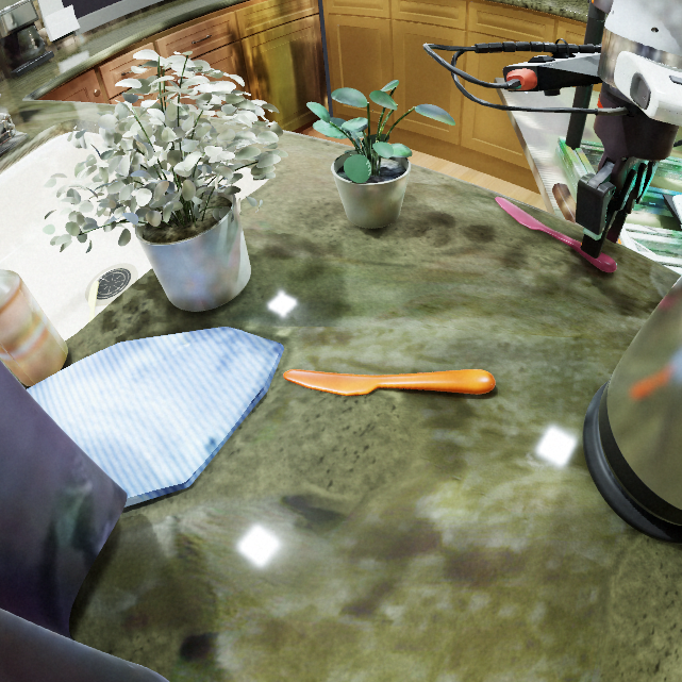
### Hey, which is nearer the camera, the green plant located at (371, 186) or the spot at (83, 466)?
The spot at (83, 466).

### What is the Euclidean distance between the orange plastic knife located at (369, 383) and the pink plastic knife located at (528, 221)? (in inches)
About 11.3 inches.

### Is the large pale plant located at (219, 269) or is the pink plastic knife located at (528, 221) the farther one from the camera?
The pink plastic knife.

